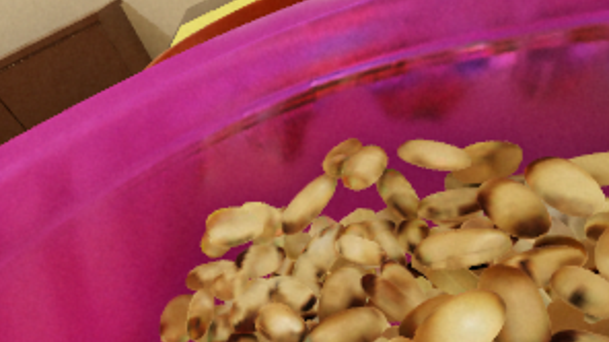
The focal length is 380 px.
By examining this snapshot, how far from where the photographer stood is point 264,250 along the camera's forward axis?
0.343 ft

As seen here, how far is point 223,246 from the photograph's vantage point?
0.101m

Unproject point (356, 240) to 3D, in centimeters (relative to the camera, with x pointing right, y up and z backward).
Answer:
(1.3, -1.8, -9.7)

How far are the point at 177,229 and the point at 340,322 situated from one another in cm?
5.3

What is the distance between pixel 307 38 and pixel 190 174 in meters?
0.047

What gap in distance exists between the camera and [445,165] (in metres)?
0.100

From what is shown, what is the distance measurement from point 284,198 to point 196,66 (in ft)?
0.142

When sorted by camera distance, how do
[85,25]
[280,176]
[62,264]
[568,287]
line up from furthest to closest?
[85,25]
[280,176]
[62,264]
[568,287]

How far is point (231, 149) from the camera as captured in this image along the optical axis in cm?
10.7

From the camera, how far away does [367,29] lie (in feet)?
0.341

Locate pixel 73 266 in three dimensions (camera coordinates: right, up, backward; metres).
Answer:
(-0.059, -0.024, -0.090)

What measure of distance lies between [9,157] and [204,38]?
0.410m

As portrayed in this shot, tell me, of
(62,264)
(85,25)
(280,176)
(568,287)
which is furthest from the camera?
(85,25)

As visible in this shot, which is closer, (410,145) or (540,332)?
(540,332)

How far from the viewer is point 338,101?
0.352ft

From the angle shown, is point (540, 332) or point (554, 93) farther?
point (554, 93)

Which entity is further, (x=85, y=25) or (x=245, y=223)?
(x=85, y=25)

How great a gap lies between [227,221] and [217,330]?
0.094 ft

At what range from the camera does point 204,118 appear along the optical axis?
0.106 m

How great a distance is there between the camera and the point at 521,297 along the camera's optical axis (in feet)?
0.220

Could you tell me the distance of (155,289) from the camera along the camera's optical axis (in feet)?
0.338

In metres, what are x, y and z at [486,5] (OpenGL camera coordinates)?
(0.041, 0.037, -0.097)

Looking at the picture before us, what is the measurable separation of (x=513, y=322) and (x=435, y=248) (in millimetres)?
24
